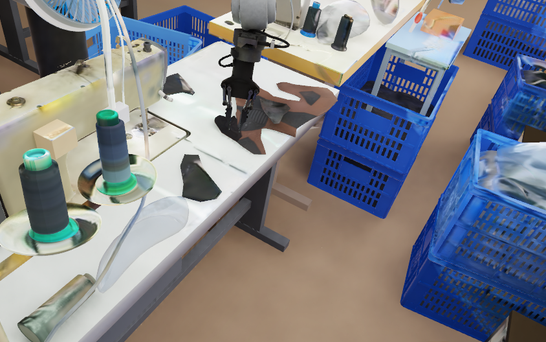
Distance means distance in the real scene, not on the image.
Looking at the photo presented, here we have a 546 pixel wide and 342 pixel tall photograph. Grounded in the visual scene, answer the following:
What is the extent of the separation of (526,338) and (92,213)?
1.173 meters

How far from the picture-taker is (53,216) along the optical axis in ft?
1.767

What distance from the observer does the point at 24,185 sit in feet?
1.678

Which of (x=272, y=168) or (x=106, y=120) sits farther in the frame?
(x=272, y=168)

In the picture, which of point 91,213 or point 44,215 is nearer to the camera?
point 44,215

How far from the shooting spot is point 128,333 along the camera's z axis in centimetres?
130.3

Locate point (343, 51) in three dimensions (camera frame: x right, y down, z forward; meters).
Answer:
(0.259, -0.441, 1.604)

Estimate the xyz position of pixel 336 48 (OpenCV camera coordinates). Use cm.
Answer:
(23.2, -45.1, 159.9)

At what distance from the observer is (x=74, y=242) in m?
0.554

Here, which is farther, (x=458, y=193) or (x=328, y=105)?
(x=458, y=193)

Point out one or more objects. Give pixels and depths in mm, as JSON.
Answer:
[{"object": "black thread cone", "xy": [32, 177], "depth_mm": 502}, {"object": "thread stand", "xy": [85, 216], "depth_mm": 608}, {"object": "blue crate", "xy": [457, 224], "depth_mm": 1416}]

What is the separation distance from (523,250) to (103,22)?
53.31 inches

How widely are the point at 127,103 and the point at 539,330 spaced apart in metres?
1.245

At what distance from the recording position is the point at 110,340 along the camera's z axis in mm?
930

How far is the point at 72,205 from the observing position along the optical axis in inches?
24.43

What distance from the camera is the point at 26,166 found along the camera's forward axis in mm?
509

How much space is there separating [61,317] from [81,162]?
42.1 cm

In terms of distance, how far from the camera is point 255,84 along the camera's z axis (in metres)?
1.038
